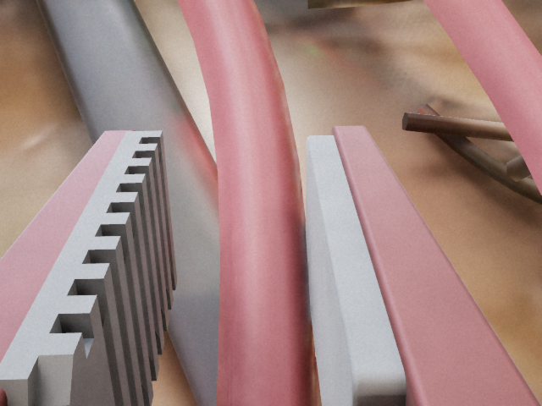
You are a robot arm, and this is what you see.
Tell me if point (x=207, y=387) is farther away than point (x=233, y=220). Answer: Yes
Tell me how far into the scene point (x=291, y=65) sits, measured from the camera. In meters, please. Answer: 0.218 m
At what distance from the camera does point (x=246, y=6) appear (meters)? Answer: 0.091 m
How far do you reckon point (x=207, y=387) is from point (x=291, y=65) (meters)? Answer: 0.115 m
Find the depth of point (x=57, y=22). In meters, please. Answer: 0.211 m
